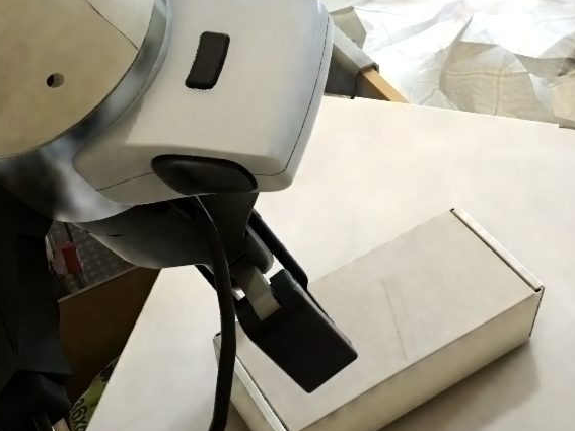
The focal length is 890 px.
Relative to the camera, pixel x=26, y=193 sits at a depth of 29.0 centimetres.
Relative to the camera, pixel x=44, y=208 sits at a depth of 30.0 centimetres.
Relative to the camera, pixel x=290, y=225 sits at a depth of 60.7 centimetres.
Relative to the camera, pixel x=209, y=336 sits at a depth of 55.0 centimetres.
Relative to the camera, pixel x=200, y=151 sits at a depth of 26.2 centimetres.
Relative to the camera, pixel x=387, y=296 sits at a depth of 49.8 centimetres.
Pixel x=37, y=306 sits 30.0 centimetres from the camera.
